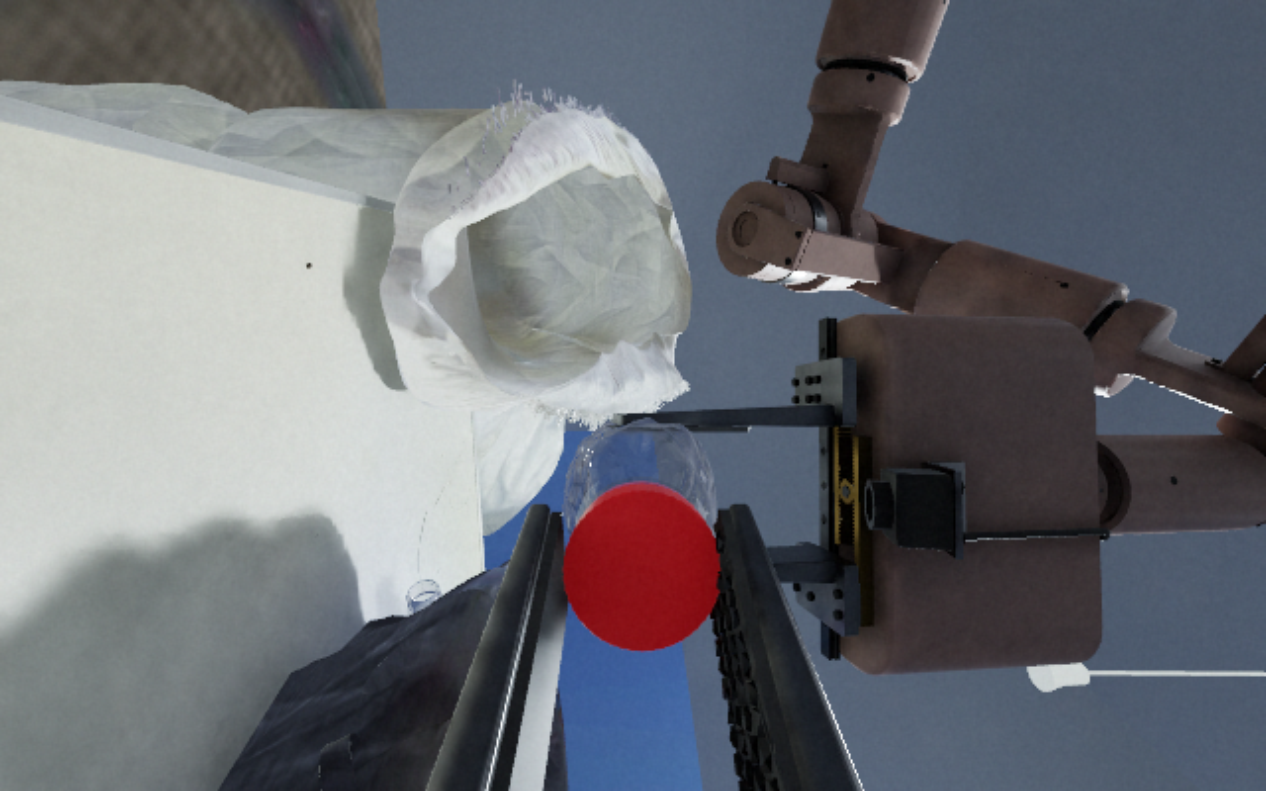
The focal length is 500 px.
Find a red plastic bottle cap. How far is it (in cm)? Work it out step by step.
Pixel: (645, 594)
Opposite edges: (641, 482), (641, 652)
Apparent span = 652 - 482 = 170 px
Actual span ≈ 3.1 cm
Depth = focal length × actual span / apparent span = 500 × 3.1 / 170 = 9.1 cm
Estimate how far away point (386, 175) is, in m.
0.607
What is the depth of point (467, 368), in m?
0.414
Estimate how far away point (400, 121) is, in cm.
65.1
